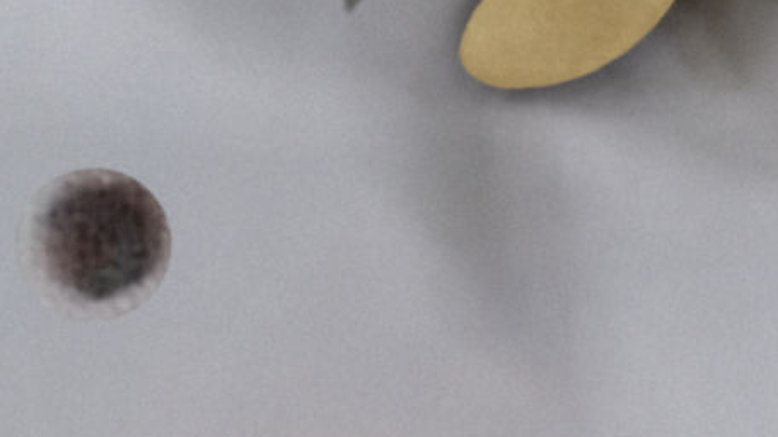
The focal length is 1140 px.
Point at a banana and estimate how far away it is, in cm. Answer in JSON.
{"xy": [545, 0], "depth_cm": 14.4}
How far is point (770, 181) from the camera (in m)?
0.17
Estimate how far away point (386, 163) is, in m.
0.17
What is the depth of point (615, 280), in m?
0.17
